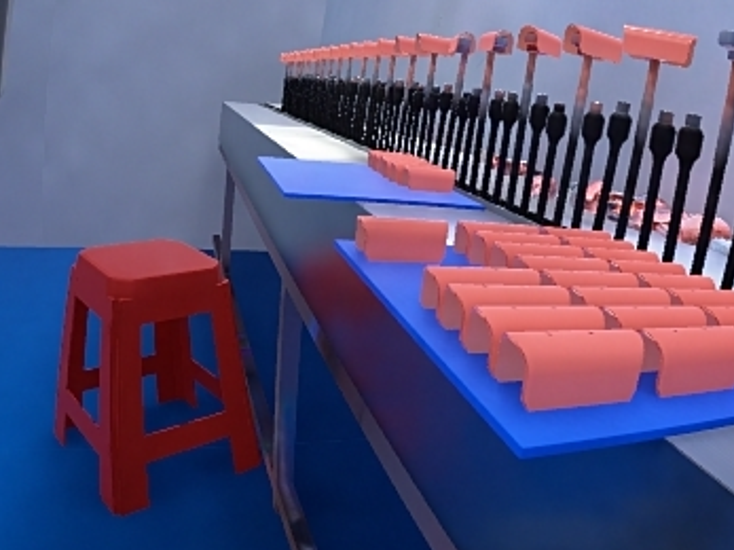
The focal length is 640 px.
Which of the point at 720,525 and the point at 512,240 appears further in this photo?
the point at 512,240

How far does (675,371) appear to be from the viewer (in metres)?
0.306

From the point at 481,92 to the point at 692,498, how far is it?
79.3 centimetres

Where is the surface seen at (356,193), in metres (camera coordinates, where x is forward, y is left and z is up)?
(0.809, 0.014, 0.103)

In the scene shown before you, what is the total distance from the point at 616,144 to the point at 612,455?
1.366ft

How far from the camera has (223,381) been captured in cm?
149.1

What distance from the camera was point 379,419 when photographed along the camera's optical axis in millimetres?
679

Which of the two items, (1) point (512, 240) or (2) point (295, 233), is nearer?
(1) point (512, 240)

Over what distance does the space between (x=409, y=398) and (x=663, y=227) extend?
0.441 metres

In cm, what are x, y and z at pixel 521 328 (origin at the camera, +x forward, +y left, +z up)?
(31.5, -7.8, -2.7)

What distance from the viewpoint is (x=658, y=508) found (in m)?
0.275

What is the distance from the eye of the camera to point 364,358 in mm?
731

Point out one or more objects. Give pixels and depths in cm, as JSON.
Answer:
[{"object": "black conveyor", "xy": [318, 104], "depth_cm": 197.7}, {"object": "blue tray board", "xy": [504, 407], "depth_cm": 28.5}]

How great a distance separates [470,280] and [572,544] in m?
0.172

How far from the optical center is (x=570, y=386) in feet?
0.939

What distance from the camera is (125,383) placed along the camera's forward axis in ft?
4.287

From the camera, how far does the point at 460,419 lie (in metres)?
0.491

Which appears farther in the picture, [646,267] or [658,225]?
[658,225]
